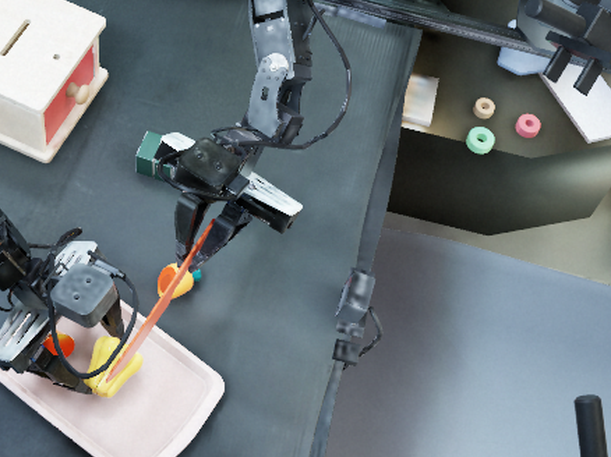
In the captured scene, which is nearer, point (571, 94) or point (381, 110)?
point (381, 110)

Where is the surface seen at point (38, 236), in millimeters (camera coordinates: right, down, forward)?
(-301, 9, 1277)

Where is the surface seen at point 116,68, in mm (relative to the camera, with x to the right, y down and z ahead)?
(-234, -198, 1407)

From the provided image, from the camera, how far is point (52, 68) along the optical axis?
125.9cm

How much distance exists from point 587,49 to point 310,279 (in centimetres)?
40.2

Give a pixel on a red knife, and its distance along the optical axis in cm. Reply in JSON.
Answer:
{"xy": [141, 337], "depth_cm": 113.5}

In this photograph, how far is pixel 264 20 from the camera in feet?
3.61

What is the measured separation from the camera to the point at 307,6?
1.11 metres

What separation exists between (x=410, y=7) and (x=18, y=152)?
545mm

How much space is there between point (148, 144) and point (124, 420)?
0.32 meters

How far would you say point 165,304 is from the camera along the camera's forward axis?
1.15m

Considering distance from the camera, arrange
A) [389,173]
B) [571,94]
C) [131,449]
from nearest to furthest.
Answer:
[131,449] < [389,173] < [571,94]

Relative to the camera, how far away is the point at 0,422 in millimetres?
1165

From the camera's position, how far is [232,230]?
110.8 cm

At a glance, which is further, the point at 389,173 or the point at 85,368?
the point at 389,173

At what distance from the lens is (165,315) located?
4.099 ft

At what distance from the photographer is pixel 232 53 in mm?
1442

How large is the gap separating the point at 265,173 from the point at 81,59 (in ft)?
0.83
